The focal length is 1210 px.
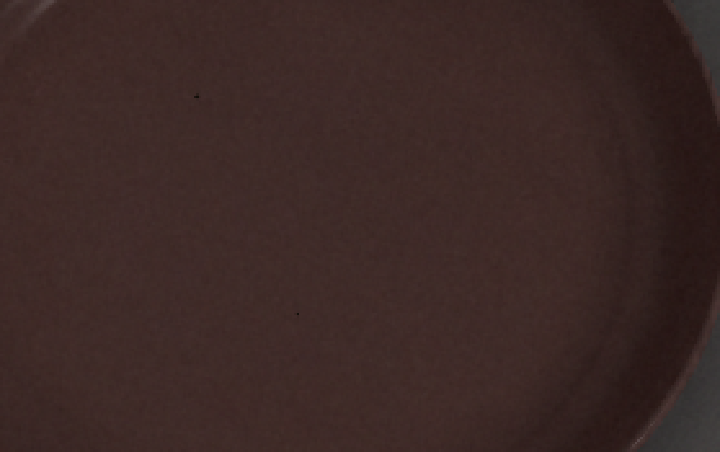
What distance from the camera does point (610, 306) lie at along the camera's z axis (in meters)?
0.286

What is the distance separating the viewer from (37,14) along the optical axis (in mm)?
313

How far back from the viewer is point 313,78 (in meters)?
0.311

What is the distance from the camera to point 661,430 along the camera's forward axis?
0.281m

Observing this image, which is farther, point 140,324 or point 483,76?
point 483,76

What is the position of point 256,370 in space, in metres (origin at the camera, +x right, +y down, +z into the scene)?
(-0.024, 0.033, 0.276)

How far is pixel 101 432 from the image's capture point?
0.877ft

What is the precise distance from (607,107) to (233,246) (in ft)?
0.322

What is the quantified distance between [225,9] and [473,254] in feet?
0.305

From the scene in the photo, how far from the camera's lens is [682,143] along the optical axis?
0.294m

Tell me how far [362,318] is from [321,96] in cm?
6.1

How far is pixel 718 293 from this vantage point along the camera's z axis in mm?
266

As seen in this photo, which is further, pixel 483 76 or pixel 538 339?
pixel 483 76

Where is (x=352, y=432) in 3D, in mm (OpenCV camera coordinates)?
(-2, 46, 271)

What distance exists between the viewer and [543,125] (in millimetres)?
308

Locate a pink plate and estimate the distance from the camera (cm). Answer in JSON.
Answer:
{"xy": [455, 259], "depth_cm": 29.1}

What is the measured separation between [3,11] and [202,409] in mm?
119
